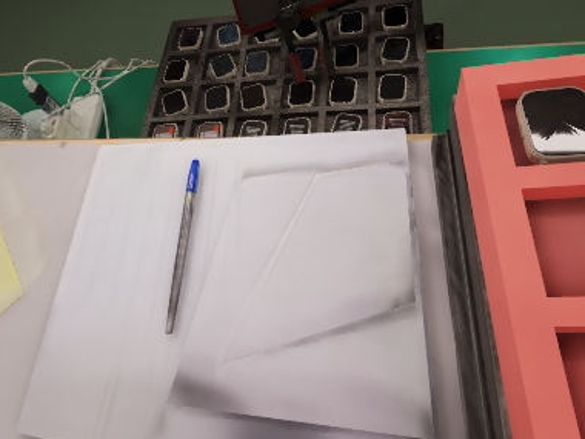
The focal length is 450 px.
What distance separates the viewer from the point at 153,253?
14.73 inches

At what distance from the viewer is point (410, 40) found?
66.8cm

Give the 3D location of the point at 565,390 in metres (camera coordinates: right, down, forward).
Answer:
(0.114, 0.070, 0.193)

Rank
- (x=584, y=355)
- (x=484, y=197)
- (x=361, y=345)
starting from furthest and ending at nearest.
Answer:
(x=361, y=345) → (x=484, y=197) → (x=584, y=355)

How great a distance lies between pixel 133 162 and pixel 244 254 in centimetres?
15.4

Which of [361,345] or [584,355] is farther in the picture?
[361,345]

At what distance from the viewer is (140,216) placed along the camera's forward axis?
0.392 metres

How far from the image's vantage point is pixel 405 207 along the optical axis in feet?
1.088

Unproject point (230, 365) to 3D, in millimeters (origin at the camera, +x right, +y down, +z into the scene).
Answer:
(-43, 101, 320)

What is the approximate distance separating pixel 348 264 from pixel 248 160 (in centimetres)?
13.3

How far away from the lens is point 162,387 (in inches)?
12.92

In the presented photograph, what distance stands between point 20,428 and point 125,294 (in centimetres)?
11.4

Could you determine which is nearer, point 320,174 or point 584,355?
point 584,355

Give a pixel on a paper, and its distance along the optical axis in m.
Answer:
(310, 270), 0.332 m

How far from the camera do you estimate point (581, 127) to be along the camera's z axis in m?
0.239

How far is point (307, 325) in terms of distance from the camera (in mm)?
316

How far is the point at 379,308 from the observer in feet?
1.007

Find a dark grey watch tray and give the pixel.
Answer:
(419, 96)

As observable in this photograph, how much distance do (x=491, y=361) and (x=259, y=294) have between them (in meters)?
0.160
